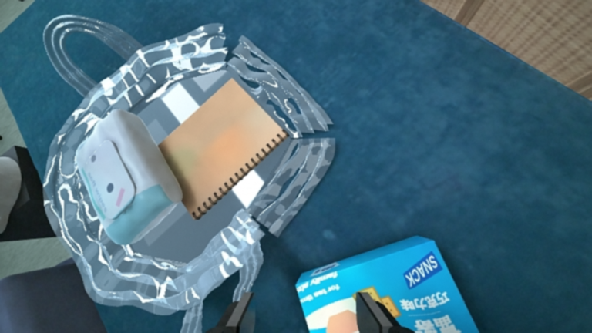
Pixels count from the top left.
Tell me the distance from the viewpoint to the clear plastic bag at column 160, row 264. Report lengths in centimetres. No need to be exact. Format: JSON
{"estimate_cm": 31}
Camera-wise, the tan spiral notebook at column 210, row 172 or point column 580, row 62, which is closer? Format: JSON
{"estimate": "tan spiral notebook at column 210, row 172"}
does point column 420, row 126 exceed 61 centimetres in distance from the camera
Format: JSON
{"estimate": false}
Is point column 449, row 225 less than 60 centimetres out from the lens? Format: JSON
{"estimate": true}
Camera distance of point column 565, row 27 in centimetres? No need to be exact. Format: JSON
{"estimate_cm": 59}
Range to point column 391, row 237 in centimetres? No need to be exact. Format: JSON
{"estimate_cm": 27}
How far do you reckon point column 391, row 237 is from point column 449, row 225 in centimetres? No need to be exact. Format: JSON
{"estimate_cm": 7}
Report the depth value at point column 52, row 254. Report lengths in centimetres. No need to be exact. Format: JSON
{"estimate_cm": 124}
